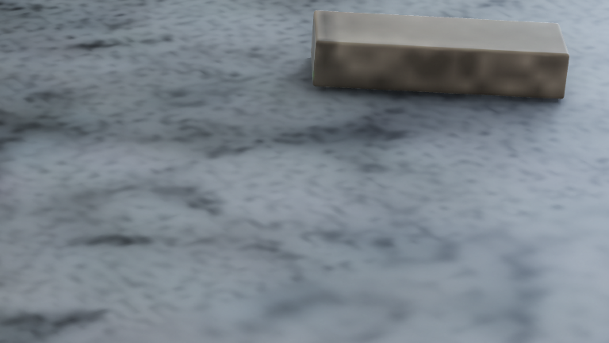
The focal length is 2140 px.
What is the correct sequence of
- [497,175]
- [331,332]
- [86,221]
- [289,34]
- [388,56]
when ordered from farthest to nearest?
[289,34] > [388,56] > [497,175] > [86,221] > [331,332]

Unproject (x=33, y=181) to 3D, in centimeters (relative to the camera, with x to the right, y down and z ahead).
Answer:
(-7.2, 0.3, 57.1)

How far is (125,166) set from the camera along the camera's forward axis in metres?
0.583

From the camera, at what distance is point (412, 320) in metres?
0.519

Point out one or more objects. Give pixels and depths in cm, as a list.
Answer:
- wooden block (450, 61): 63.4 cm

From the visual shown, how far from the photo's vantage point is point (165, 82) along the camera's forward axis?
0.634 m

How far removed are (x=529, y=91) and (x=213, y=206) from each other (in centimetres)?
12.1

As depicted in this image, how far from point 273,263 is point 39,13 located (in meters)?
0.172

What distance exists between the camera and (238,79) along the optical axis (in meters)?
0.640

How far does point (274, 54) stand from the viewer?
0.658 m

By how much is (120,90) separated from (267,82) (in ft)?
0.147

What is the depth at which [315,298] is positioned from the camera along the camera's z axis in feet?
1.724

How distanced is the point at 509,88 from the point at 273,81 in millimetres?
71

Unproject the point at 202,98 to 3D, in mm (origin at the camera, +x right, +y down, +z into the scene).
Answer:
(-30, -21, 626)

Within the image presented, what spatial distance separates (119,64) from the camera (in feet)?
2.112

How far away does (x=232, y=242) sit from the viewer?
54.8cm

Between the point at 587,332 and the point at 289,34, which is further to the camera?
the point at 289,34

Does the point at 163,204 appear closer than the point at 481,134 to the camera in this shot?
Yes
